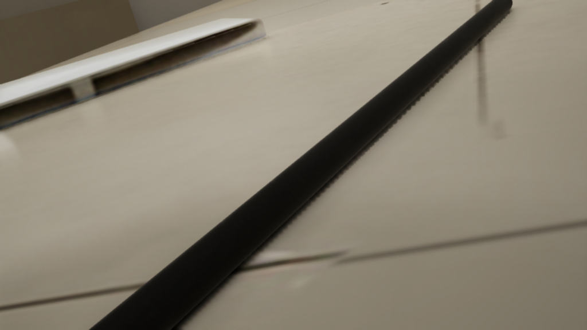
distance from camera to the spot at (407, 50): 37.7 centimeters
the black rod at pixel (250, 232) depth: 16.6 centimeters
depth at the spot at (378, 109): 23.6 centimeters
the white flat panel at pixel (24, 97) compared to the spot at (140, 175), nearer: The spot at (140, 175)
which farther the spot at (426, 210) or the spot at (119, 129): The spot at (119, 129)
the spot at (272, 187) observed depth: 18.2 centimeters
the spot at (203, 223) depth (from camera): 20.1 centimeters
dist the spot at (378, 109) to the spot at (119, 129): 21.2 centimeters
